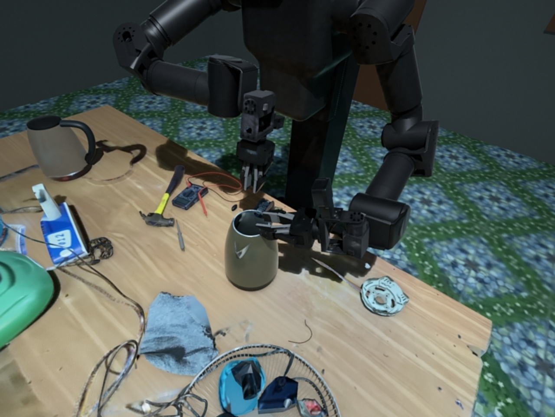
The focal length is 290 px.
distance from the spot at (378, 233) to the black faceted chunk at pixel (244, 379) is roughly 16.1 inches
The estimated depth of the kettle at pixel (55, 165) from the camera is 40.5 inches.
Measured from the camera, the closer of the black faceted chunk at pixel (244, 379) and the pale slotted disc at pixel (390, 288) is the black faceted chunk.
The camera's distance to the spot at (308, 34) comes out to 25.4 inches.
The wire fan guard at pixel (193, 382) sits 23.5 inches from the camera.
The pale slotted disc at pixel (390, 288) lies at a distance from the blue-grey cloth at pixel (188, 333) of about 21.4 inches.
